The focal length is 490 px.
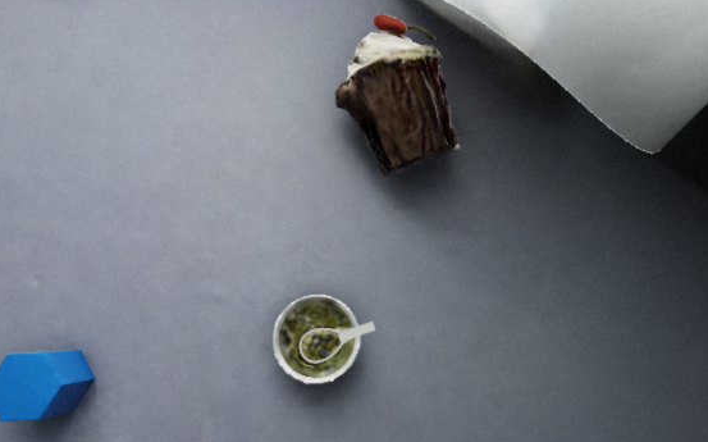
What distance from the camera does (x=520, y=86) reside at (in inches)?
11.82

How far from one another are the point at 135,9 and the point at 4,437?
24.3 cm

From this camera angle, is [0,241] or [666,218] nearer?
[0,241]

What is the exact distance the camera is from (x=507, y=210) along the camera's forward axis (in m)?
0.28

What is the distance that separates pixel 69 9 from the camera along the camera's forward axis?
29.6 cm

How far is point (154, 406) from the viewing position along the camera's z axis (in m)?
0.25

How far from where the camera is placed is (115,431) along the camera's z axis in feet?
0.80

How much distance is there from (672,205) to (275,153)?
0.780 ft

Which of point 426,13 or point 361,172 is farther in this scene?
point 426,13

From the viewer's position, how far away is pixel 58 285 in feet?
0.85

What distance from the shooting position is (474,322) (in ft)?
0.87

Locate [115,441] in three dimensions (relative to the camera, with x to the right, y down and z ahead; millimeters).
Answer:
(-119, 110, 244)

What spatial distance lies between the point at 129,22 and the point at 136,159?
86 mm

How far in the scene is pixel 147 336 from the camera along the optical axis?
25.6 cm

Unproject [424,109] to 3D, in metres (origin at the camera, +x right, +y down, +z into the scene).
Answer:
(0.035, -0.055, 0.242)

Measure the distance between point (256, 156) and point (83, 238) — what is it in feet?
0.34
